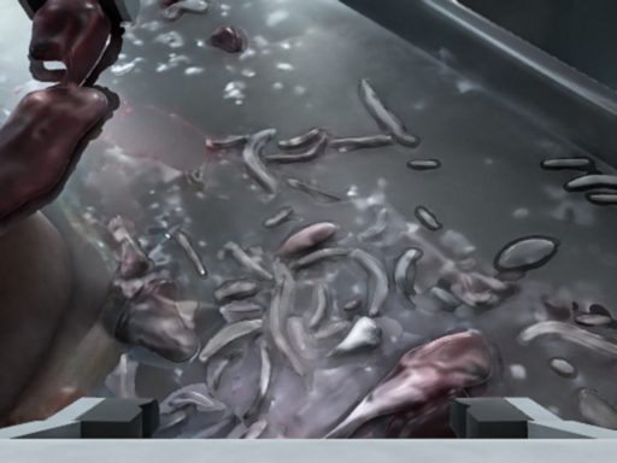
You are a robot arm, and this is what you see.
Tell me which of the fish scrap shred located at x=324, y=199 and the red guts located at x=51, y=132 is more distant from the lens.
The fish scrap shred
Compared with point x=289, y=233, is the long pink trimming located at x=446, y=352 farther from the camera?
No
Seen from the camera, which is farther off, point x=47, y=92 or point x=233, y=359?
Point x=233, y=359
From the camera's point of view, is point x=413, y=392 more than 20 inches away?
No
